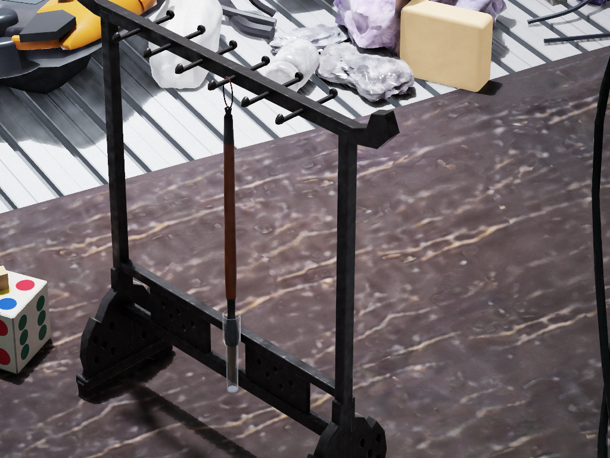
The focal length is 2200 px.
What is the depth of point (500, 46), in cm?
222.4
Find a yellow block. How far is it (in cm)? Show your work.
Location: (440, 37)
Opposite edges: (400, 34), (491, 55)
Size in the image = sqrt((491 - 400)^2 + (55 - 34)^2) = 93 px
Actual size ≈ 9.1 cm
Depth = focal length * actual size / size in the image = 2200 * 9.1 / 93 = 215.3 cm
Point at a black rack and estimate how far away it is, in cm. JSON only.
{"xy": [269, 371], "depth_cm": 160.5}
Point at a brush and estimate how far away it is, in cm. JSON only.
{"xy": [228, 155], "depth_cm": 152.0}
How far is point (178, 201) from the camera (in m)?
1.97
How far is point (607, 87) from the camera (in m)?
1.35
